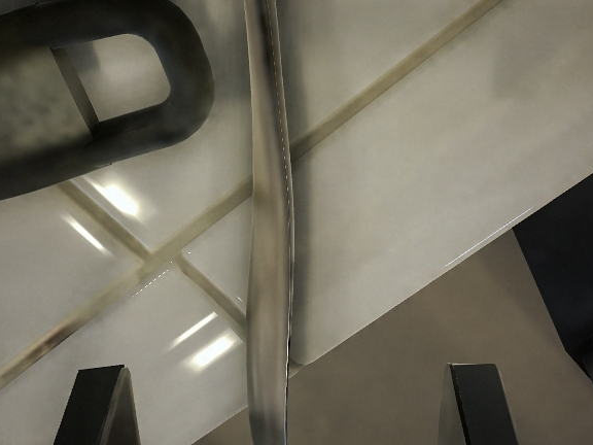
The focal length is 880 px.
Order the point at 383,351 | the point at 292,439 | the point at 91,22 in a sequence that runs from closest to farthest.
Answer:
the point at 91,22 → the point at 383,351 → the point at 292,439

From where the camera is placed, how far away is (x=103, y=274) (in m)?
0.175

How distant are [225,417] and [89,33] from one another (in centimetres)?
9.8

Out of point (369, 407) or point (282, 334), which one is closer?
point (282, 334)

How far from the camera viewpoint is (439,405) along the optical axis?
4.620 ft

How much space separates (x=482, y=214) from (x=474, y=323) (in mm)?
1193

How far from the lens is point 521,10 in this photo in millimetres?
148

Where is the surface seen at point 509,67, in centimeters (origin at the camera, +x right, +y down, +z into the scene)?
(3.7, -2.7, 15.3)

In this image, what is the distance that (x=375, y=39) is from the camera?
0.495ft

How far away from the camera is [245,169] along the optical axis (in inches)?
6.43

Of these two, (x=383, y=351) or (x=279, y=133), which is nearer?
(x=279, y=133)

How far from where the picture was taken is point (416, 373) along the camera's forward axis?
1.374 meters

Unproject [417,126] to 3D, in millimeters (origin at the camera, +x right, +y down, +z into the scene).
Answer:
(22, -17, 159)

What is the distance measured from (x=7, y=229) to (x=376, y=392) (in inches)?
49.86

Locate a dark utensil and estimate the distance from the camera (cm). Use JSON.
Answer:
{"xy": [26, 120], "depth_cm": 13.2}

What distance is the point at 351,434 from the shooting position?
1438 mm

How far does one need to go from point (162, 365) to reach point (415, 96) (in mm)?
78

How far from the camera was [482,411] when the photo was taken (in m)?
0.105
